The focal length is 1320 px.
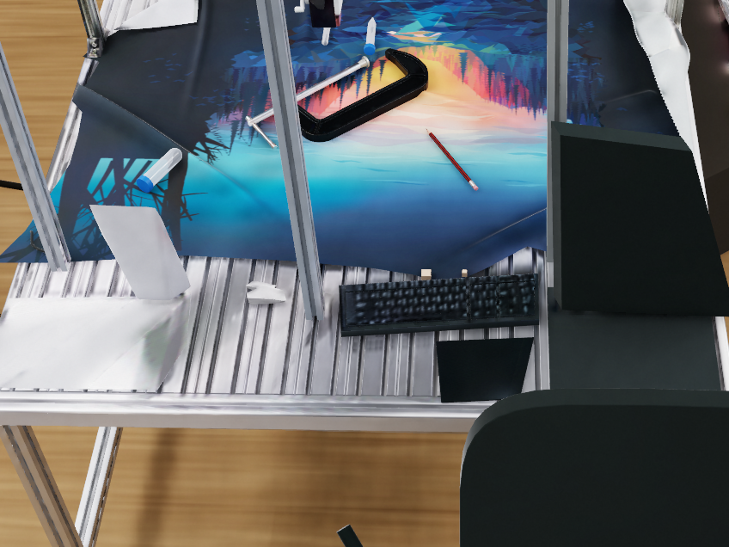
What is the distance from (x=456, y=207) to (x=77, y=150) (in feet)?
2.415

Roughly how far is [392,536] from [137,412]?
858 millimetres

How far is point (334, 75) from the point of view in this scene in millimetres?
2574

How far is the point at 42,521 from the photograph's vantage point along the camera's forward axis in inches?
94.86

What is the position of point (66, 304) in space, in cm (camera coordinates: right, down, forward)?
(-50.6, 5.2, 224.6)

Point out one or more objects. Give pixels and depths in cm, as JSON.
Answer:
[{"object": "black keyboard", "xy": [436, 307], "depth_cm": 215.7}, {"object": "crumpled white tissue", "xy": [260, 294], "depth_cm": 221.0}, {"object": "white sheet", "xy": [104, 343], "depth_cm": 217.8}, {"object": "large clear plastic tube", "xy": [156, 169], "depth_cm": 241.6}]

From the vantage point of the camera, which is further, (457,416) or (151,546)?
(151,546)

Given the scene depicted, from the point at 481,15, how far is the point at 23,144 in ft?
3.443

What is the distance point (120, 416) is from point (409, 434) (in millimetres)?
974

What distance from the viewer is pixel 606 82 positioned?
99.75 inches

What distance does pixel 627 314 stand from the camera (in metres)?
2.146

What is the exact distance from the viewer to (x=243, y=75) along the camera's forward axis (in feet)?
8.609

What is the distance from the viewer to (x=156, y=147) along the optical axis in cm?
249.4

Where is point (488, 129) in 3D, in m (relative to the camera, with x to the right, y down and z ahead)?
(0.231, -0.268, 2.467)

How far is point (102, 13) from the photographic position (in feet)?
9.184

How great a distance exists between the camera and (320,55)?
264.9 centimetres

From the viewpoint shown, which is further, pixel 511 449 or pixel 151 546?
pixel 151 546

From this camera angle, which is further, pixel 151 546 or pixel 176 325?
pixel 151 546
